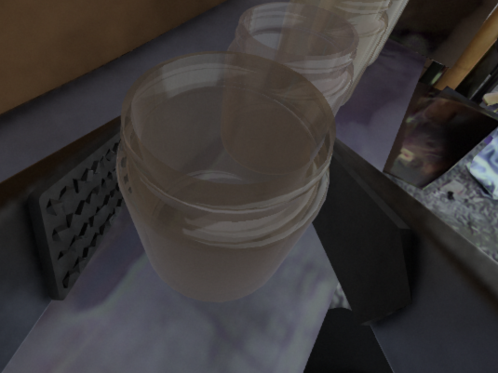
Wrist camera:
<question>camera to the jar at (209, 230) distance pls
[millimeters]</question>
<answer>About 56 mm.</answer>
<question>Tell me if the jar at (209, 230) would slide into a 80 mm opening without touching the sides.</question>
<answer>yes</answer>
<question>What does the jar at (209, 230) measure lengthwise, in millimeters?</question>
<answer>I'd guess 78 mm.</answer>
